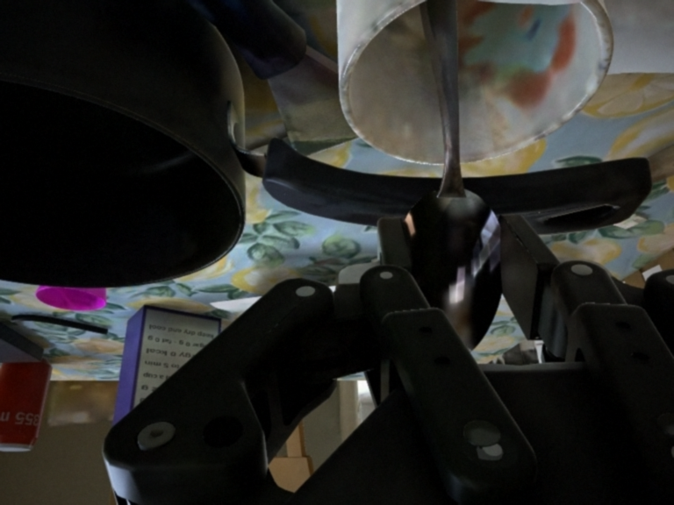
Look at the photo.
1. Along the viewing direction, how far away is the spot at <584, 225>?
23.1 centimeters.
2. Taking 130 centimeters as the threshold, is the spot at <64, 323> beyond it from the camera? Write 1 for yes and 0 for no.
0
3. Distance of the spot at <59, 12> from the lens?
19.7 centimeters, roughly.
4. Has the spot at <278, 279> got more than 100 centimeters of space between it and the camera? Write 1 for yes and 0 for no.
0
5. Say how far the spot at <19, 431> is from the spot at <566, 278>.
It comes to 80.8 centimeters.
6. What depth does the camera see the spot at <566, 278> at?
Approximately 12.1 centimeters.
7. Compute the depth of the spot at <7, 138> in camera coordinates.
It's 33.8 centimeters away.
